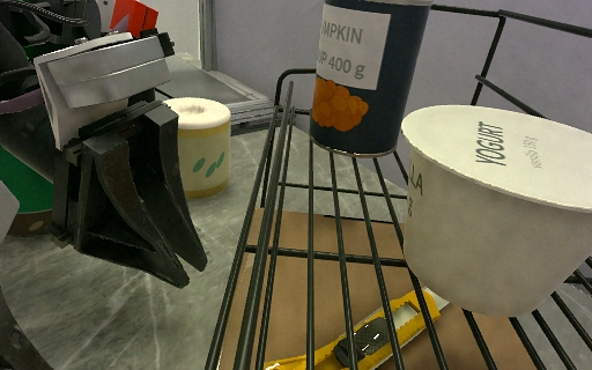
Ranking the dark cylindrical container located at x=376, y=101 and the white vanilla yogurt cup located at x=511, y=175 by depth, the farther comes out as the dark cylindrical container.
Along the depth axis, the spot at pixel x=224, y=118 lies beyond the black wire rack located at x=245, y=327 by 32.1 centimetres.
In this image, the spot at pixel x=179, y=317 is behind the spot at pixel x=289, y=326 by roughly 9.0 centimetres.
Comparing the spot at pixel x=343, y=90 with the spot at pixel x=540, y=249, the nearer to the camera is the spot at pixel x=540, y=249.
